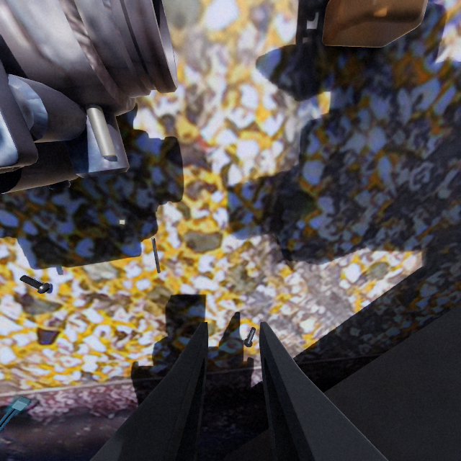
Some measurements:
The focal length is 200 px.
Want to know: the point at 133,405 or the dark screw at 33,283, nearer the gripper tips? Answer in a sentence.
The dark screw at 33,283 sits closer.

Operator check: the teal wire at 17,405 left or right of TCP? Answer in a sentence.
The answer is left.

How far do the fingertips need to slide left or right to match up with the point at 111,338? Tell me briefly.
Approximately 9.2 cm to the left.

Give the sideways, vertical and forward/back distances from the fingertips to the point at 286,94. Answer in a sentence.
Travel 2.7 cm to the right, 11.1 cm up and 5.1 cm forward.

How far does the camera sit from the teal wire at 17,405? Tell me briefly.
Roughly 16.0 cm.

Up or down, in the image from the gripper's camera, to point the fingers at the teal wire at 17,405? Answer in a sentence.
Shift down.

